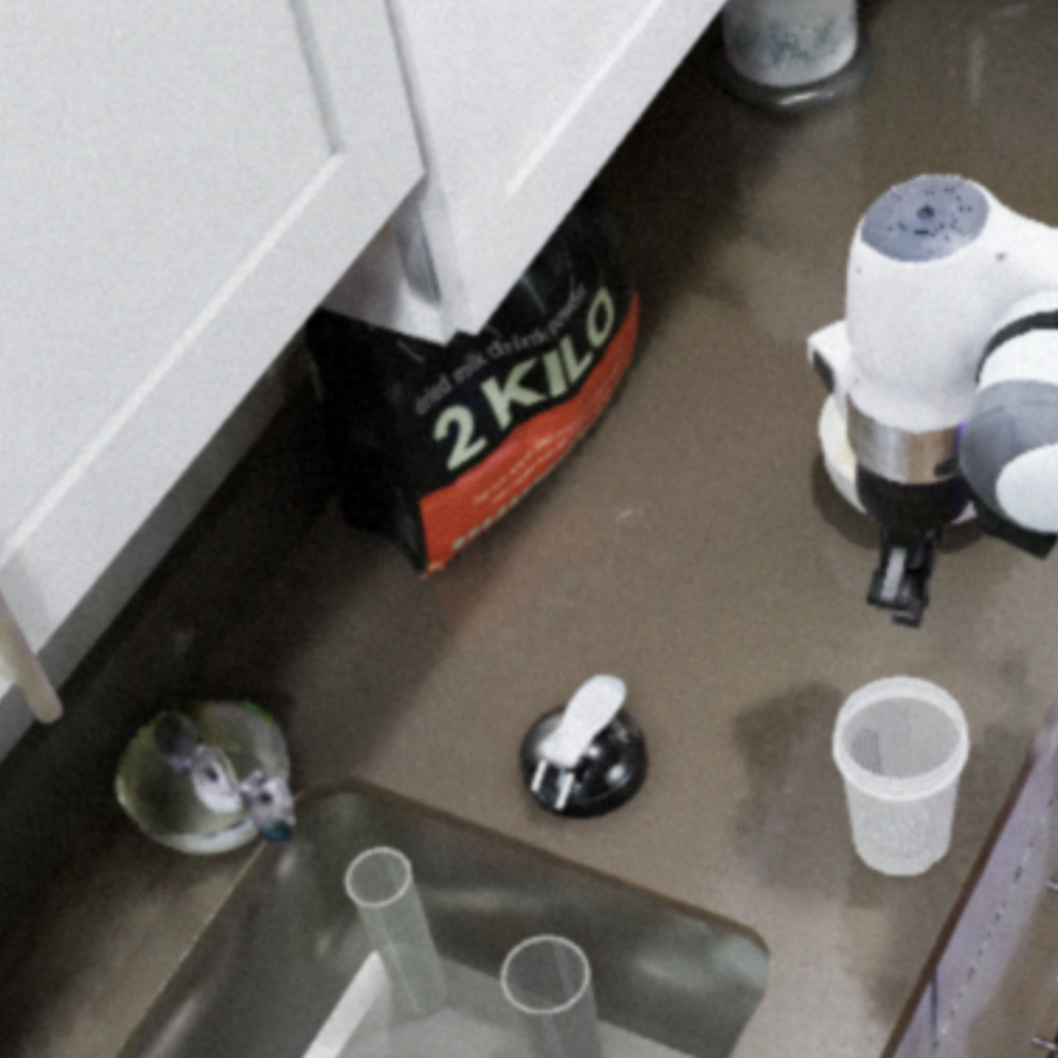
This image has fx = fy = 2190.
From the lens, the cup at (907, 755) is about 5.2 ft away.
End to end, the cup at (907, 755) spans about 0.5 ft.
